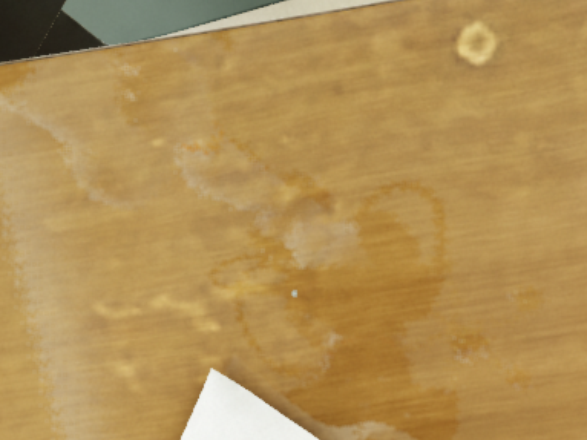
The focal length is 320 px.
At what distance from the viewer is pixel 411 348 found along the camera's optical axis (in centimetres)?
11.5

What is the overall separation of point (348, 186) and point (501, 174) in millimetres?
62

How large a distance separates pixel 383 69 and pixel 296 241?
77 millimetres

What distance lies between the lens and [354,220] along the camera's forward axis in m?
0.128

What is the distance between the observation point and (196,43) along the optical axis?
15.4 cm

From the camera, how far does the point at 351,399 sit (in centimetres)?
11.9

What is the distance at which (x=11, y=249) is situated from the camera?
164mm

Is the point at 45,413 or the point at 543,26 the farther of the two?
the point at 45,413

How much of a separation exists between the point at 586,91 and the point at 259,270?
14.9 cm

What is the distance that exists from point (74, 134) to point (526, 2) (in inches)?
7.44

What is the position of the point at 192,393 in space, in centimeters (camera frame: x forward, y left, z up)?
(13.6, 3.8, -7.2)

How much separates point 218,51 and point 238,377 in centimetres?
13.2

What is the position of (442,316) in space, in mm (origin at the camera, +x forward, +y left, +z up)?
(113, -60, -39)

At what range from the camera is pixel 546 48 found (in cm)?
11.7

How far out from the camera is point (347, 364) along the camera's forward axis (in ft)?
0.397

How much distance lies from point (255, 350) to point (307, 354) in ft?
0.070

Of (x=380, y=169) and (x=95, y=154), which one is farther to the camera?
(x=95, y=154)

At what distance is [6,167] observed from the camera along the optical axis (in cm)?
16.8

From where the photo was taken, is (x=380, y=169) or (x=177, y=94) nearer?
(x=380, y=169)

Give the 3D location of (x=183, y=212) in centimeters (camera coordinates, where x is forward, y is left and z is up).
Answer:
(14.7, 4.0, 0.1)

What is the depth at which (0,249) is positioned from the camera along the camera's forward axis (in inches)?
6.48
